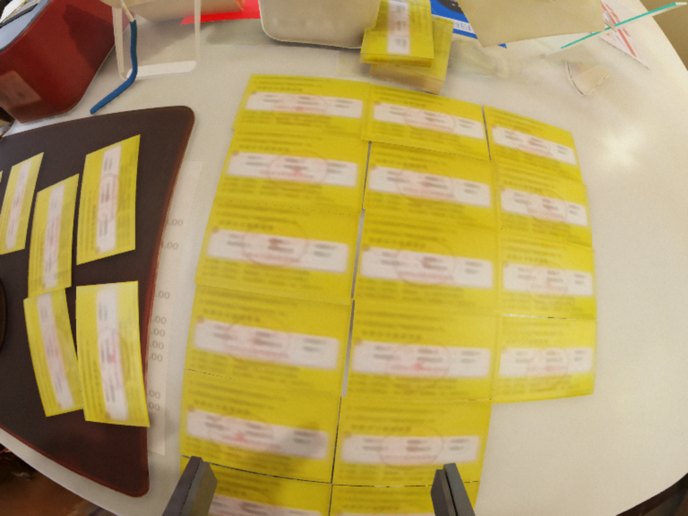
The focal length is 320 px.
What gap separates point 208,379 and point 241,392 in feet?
0.07

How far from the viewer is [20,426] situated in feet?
0.45

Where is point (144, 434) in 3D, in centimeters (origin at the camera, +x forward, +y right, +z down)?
(15.1, -12.2, 10.8)

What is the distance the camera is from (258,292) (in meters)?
0.18

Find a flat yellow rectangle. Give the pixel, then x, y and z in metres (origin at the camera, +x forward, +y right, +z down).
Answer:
(111, 380), at (0.156, -0.145, 0.076)

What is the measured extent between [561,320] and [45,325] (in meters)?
0.36

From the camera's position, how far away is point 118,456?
0.14 m

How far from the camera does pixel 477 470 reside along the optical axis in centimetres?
15.7

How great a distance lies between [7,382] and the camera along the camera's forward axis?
0.14 meters

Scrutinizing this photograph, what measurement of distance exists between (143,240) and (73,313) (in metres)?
0.08

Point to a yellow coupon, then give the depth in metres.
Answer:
(554, 271), 0.189 metres

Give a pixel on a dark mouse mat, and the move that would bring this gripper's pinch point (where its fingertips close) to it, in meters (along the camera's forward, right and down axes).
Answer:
[79,439], offset (0.049, -0.173, 0.045)

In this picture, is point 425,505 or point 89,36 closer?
point 425,505

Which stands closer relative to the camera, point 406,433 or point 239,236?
point 406,433

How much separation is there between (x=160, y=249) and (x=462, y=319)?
18.7cm

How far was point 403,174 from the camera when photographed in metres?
0.20

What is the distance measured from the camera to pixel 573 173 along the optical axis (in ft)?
0.69

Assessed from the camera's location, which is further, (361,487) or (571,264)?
(571,264)

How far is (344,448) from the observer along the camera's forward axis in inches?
6.26

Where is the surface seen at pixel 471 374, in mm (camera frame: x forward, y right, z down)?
(172, 75, 69)
